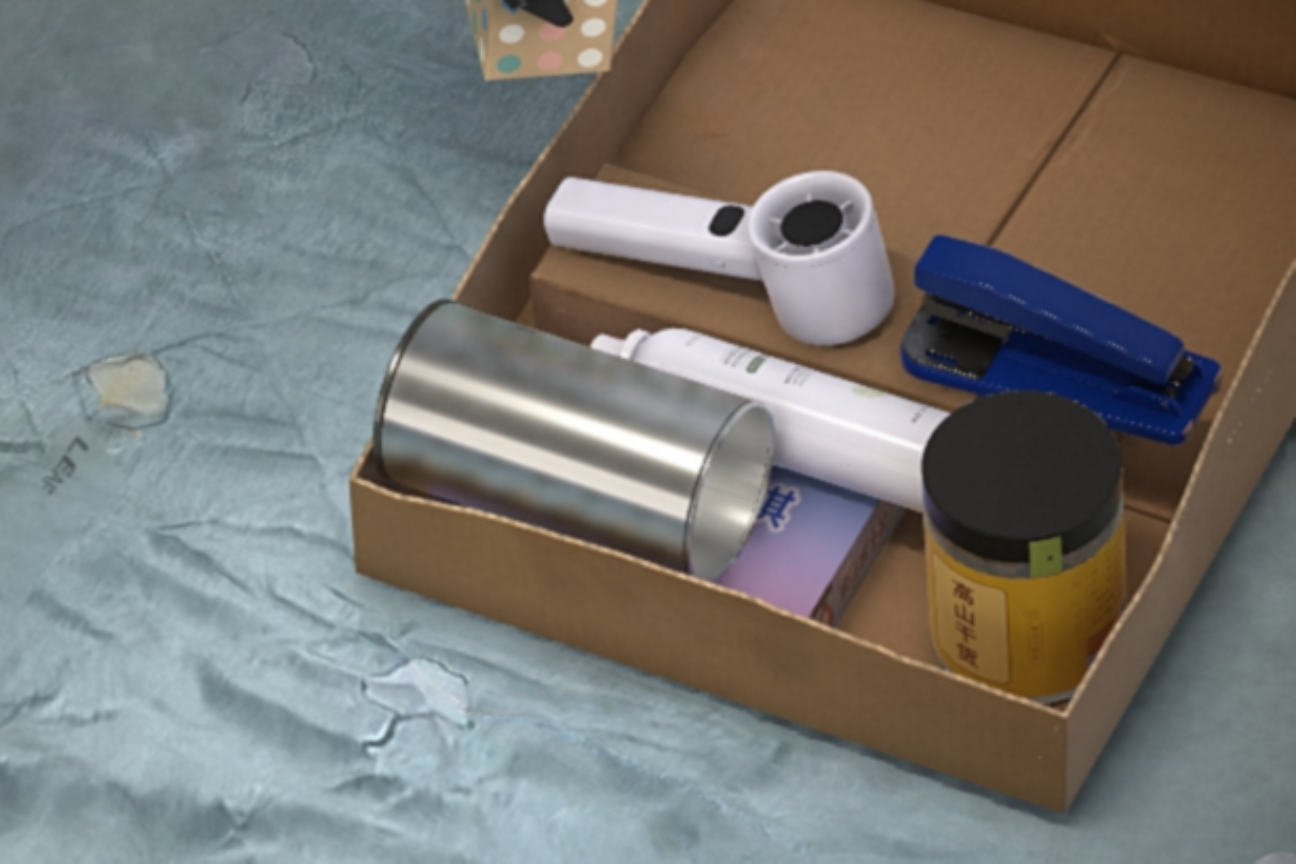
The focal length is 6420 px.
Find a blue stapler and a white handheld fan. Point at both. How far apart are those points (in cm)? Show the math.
Blue stapler: pixel (1037, 331), depth ≈ 275.3 cm
White handheld fan: pixel (812, 253), depth ≈ 276.7 cm
Difference in the image plane ≈ 10.2 cm
Depth difference = 276.7 − 275.3 = 1.4 cm
Distance = √(difference in the image plane² + depth difference²) = √(10.2² + 1.4²) = 10.3 cm
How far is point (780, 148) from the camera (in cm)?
297.9
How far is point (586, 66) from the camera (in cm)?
280.5
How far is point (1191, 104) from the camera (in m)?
2.974
